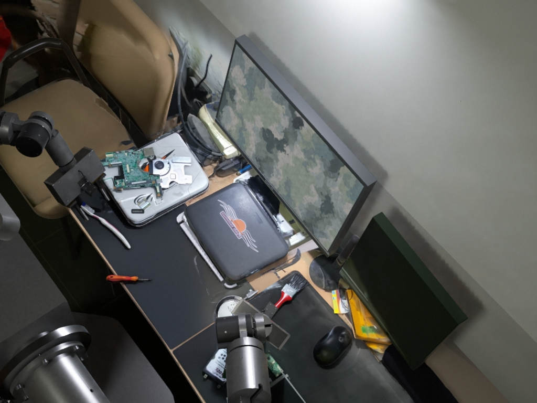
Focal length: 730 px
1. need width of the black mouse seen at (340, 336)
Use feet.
0.2 feet
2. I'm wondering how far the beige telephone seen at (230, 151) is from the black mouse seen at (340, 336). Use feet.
2.0 feet
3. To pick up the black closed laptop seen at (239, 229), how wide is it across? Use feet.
Something like 0.7 feet.
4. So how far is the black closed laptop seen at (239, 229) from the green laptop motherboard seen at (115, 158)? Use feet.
I'd say 1.3 feet.
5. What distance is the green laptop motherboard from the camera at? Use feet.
It's about 6.8 feet away.
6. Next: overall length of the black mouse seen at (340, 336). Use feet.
0.4 feet end to end.
